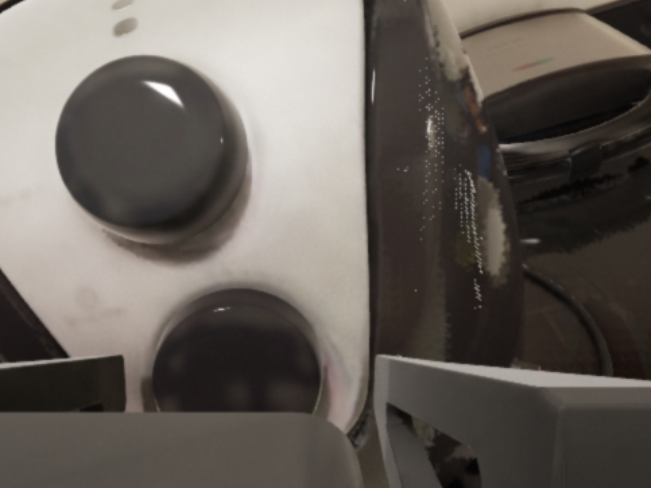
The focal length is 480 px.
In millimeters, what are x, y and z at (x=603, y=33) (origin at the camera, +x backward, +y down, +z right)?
(-514, -219, 286)

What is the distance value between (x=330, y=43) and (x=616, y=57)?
460 millimetres

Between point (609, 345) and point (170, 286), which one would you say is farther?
point (609, 345)

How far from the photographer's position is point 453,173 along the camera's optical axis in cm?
14.0

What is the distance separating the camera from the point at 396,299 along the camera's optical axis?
13.6 cm

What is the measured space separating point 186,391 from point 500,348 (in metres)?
0.118

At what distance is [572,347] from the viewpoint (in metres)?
0.369

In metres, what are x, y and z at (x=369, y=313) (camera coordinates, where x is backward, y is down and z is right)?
(-0.135, 0.019, 0.012)

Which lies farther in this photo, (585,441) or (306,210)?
(306,210)

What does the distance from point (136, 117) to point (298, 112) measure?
0.041 metres

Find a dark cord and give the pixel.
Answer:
(582, 310)

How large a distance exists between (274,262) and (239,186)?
0.022 metres

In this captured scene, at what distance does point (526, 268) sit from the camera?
42.6cm

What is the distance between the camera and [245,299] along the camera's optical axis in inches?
4.73

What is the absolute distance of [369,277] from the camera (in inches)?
5.25

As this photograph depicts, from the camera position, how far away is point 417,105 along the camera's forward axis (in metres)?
0.132

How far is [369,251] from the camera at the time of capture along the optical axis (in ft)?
0.433

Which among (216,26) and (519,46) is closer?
(216,26)
